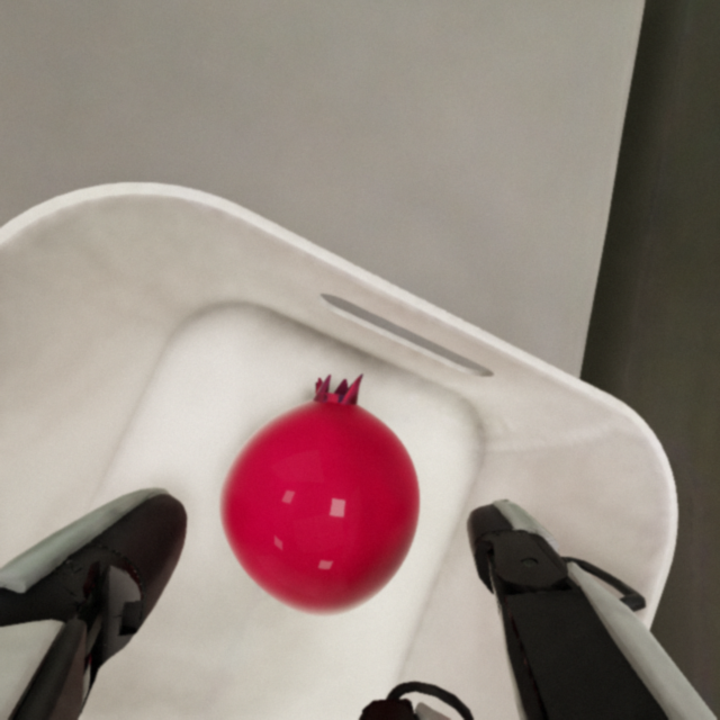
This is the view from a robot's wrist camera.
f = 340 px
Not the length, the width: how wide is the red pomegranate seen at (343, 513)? 0.067 metres.
